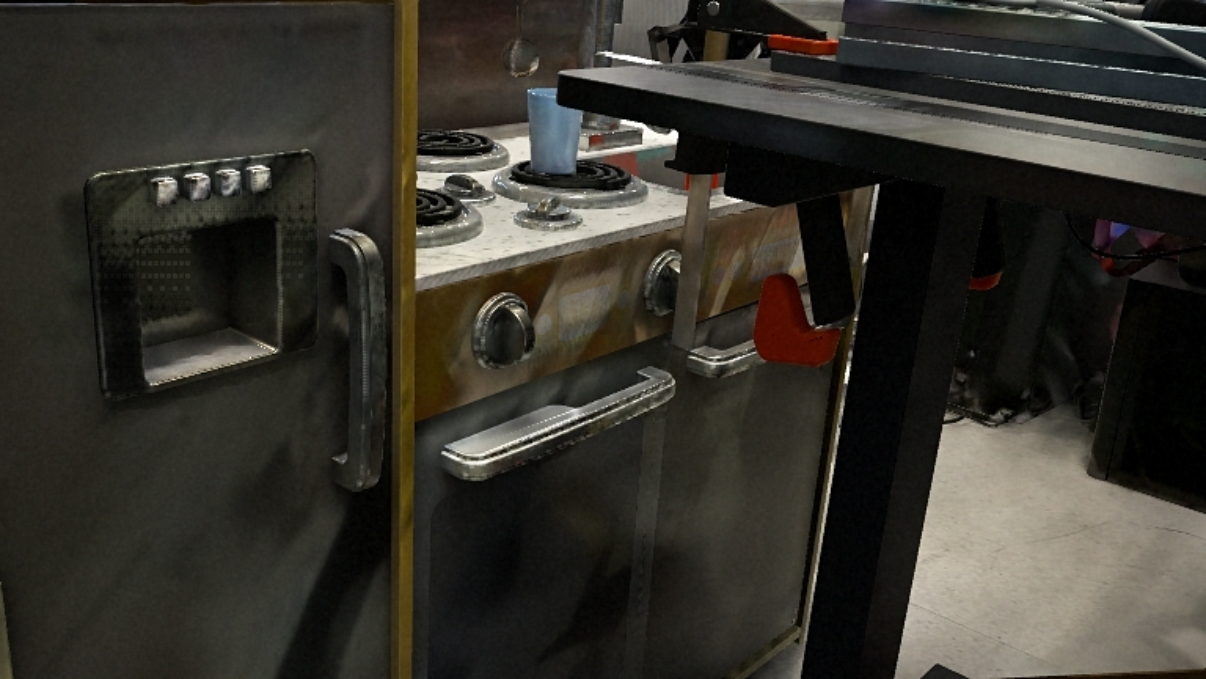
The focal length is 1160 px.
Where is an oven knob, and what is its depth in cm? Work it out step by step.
Pixel: (517, 343)
Opposite edges: (507, 298), (507, 364)
Apparent size = 364 - 298 = 66 px
True size ≈ 4.6 cm
Distance from the camera = focal length × true size / apparent size = 1160 × 4.6 / 66 = 80.8 cm
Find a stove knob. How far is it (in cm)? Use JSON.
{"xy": [548, 212], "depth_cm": 87.7}
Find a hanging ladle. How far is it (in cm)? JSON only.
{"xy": [518, 55], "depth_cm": 121.9}
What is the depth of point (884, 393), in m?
0.84
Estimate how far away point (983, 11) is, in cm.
63.1
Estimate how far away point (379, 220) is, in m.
0.71
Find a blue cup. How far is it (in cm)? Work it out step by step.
Pixel: (553, 154)
Opposite edges: (529, 131), (580, 131)
Apparent size = 580 - 529 = 51 px
True size ≈ 4.3 cm
Distance from the camera = focal length × true size / apparent size = 1160 × 4.3 / 51 = 97.8 cm
